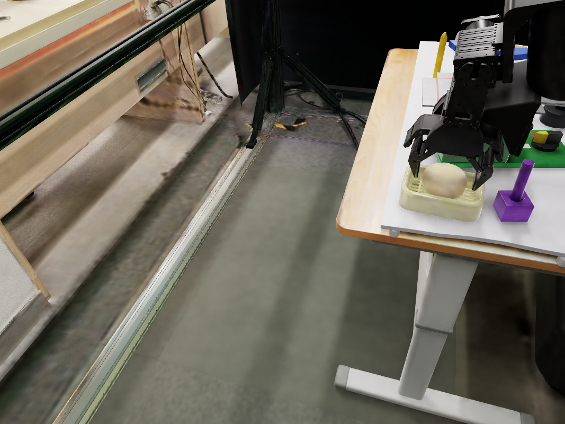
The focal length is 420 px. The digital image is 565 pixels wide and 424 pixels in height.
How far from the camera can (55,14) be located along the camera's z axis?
116.6 cm

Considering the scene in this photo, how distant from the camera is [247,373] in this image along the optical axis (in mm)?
1114

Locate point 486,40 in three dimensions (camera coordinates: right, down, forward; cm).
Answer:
(22.6, -19.1, 46.7)

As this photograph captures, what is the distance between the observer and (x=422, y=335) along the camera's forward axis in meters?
0.843

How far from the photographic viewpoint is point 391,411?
1.026 meters

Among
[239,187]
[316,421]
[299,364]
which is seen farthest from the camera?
[239,187]

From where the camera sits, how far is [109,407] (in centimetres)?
106.0

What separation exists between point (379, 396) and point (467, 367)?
26.0 cm

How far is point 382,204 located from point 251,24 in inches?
70.33

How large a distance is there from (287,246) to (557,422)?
0.868 meters

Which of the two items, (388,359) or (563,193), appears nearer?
(563,193)

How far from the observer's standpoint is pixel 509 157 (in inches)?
29.59

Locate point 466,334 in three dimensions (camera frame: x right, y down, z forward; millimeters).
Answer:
(513, 342, 1172)

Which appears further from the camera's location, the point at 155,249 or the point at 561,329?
the point at 155,249

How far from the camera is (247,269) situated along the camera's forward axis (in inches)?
54.57

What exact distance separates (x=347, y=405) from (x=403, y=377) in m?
0.169

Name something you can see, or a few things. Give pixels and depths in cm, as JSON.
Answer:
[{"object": "purple block", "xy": [507, 209], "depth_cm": 62.6}, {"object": "purple rod", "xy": [526, 164], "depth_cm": 58.7}, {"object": "round cream soap", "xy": [454, 186], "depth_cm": 63.4}]

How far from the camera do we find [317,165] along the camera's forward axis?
5.932 feet
